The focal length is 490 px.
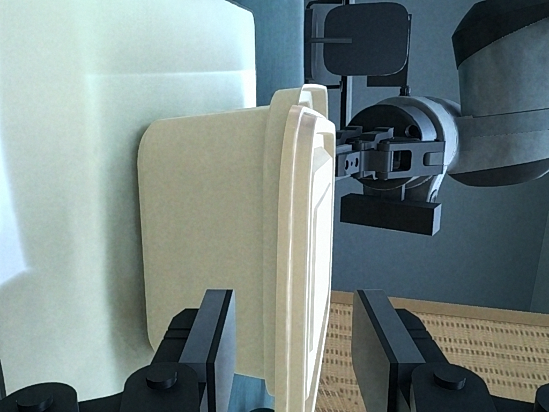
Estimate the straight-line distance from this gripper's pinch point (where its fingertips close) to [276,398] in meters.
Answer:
0.034

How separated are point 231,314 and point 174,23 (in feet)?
0.468

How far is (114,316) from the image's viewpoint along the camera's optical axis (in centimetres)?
16.7

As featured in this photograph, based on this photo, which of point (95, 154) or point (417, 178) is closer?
point (95, 154)

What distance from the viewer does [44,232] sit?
0.419ft

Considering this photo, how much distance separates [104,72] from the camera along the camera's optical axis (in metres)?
0.154

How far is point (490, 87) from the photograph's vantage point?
46.0 cm

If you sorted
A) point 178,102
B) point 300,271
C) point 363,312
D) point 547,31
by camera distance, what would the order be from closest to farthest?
point 363,312, point 300,271, point 178,102, point 547,31

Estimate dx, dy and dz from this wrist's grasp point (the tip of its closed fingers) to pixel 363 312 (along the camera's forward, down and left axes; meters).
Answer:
(-0.008, -0.007, -0.015)

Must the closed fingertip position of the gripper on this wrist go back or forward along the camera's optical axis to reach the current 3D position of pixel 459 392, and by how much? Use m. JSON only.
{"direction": "back", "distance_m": 0.043}

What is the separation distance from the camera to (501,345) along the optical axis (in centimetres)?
115.1

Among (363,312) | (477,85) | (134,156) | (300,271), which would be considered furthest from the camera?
(477,85)

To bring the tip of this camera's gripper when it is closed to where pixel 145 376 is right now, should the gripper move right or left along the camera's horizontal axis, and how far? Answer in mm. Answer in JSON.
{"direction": "left", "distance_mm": 27}

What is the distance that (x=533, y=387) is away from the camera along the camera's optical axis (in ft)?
3.564

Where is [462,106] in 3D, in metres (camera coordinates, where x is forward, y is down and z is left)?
(0.498, -0.101, -0.192)

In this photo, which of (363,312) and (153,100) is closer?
(363,312)

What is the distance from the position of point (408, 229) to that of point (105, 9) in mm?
353

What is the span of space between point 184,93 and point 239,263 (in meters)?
0.094

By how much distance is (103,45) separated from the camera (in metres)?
0.153

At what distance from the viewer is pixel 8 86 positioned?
0.112m

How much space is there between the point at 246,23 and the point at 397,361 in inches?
11.68

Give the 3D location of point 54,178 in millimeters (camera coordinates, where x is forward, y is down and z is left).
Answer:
(131, -7, 59)

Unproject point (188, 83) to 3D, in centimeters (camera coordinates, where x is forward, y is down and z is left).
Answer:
(22.9, -5.7, 4.0)

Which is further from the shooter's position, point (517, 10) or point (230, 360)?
point (517, 10)

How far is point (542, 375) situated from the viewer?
110.0cm

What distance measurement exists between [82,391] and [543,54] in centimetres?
46.2

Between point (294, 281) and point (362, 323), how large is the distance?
0.030 m
